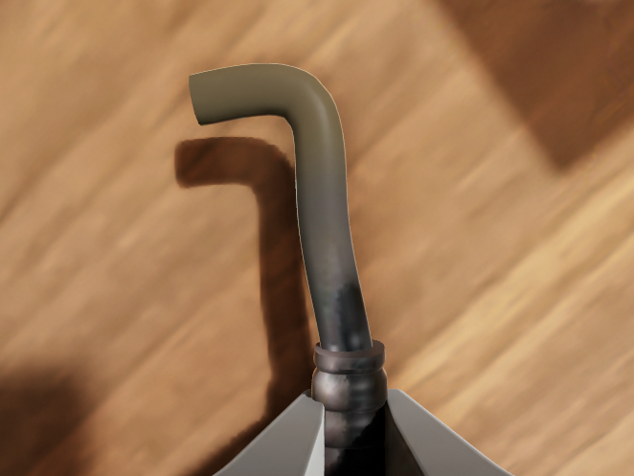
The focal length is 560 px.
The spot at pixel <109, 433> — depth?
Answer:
approximately 96 mm
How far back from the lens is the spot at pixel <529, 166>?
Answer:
approximately 86 mm
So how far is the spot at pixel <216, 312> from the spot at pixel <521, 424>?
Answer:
approximately 55 mm
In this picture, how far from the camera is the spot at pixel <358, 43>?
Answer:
approximately 84 mm
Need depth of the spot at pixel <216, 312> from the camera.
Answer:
approximately 91 mm
